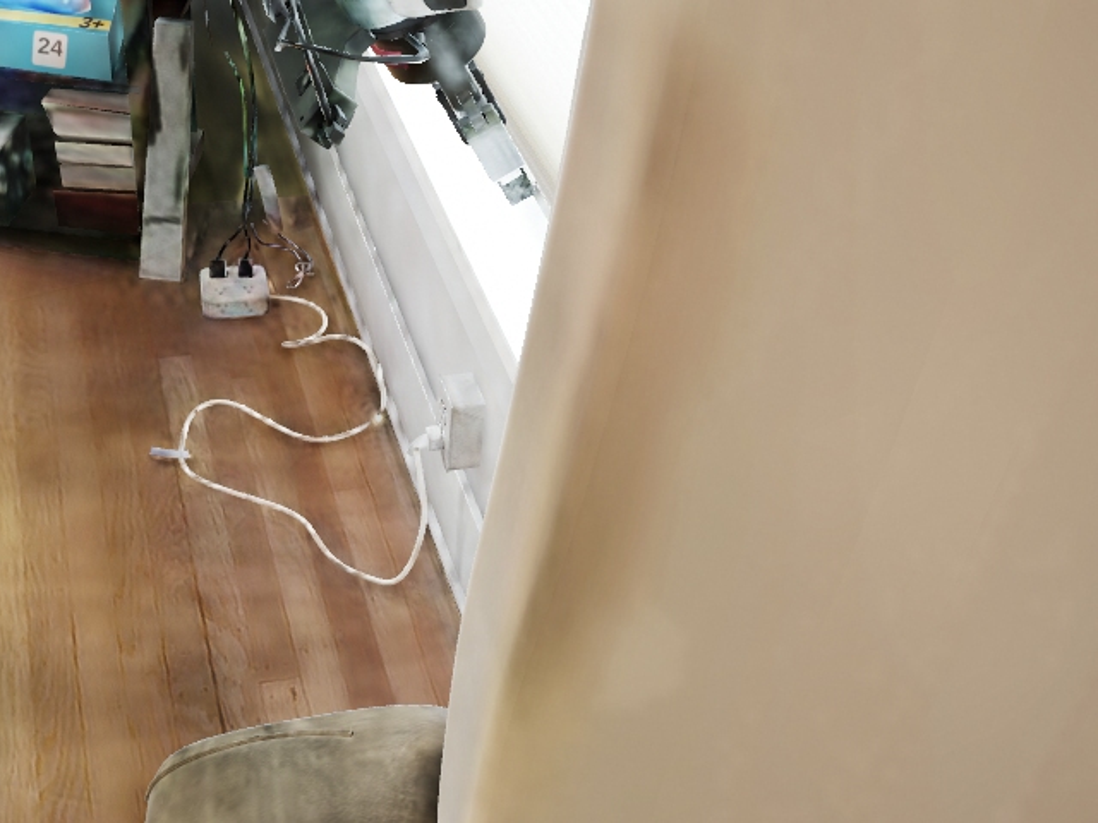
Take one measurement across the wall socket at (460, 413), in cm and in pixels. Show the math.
Real span ~ 12.1 cm
Edge pixels: (460, 373), (460, 469)
Span in the image = 469 - 373 = 96 px
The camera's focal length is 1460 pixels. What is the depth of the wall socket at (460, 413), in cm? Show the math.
Distance = focal length * real span / span in the image = 1460 * 12.1 / 96 = 184.0 cm
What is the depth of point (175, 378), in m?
2.254
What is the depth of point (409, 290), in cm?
210.9
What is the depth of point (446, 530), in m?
2.008
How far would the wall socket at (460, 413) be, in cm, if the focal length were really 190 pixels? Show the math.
Distance = focal length * real span / span in the image = 190 * 12.1 / 96 = 23.9 cm
